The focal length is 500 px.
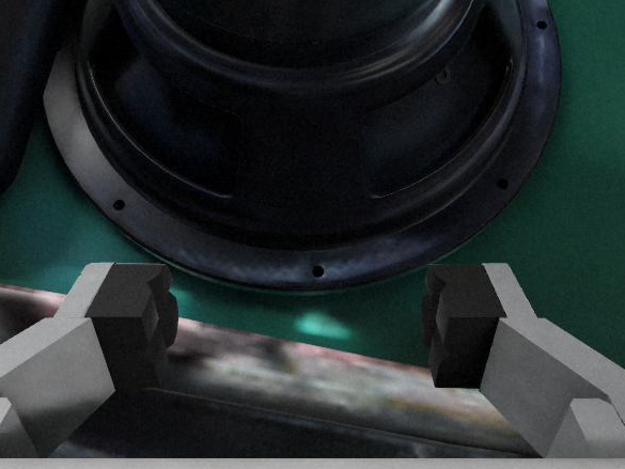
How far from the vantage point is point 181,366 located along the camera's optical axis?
164 millimetres

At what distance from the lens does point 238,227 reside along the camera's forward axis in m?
0.17

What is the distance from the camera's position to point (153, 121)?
0.18 metres

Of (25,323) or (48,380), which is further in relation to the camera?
(25,323)

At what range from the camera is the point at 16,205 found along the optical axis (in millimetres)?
191

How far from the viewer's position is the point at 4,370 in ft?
0.24

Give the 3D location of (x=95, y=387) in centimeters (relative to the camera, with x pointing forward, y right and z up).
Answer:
(8.7, -3.8, -2.7)

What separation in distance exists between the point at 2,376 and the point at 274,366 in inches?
3.95

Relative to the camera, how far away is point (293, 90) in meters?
0.14

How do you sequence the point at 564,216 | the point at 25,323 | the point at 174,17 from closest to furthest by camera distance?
1. the point at 174,17
2. the point at 25,323
3. the point at 564,216

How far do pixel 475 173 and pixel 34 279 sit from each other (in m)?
0.16

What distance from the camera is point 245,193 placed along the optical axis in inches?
6.43

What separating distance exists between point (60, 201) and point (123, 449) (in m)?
0.10

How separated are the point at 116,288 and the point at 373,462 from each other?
0.06m

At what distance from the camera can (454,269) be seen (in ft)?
0.30

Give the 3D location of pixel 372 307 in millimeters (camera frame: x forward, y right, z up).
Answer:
(179, 21, -26)

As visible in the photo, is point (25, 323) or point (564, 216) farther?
point (564, 216)

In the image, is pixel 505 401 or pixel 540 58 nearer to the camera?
pixel 505 401

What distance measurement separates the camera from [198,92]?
15.0cm

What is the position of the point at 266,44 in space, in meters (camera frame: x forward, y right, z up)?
(0.136, -0.012, 0.051)

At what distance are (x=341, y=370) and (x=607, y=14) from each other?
194mm

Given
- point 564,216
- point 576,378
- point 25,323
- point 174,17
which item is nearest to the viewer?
point 576,378

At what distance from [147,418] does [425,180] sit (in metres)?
0.12
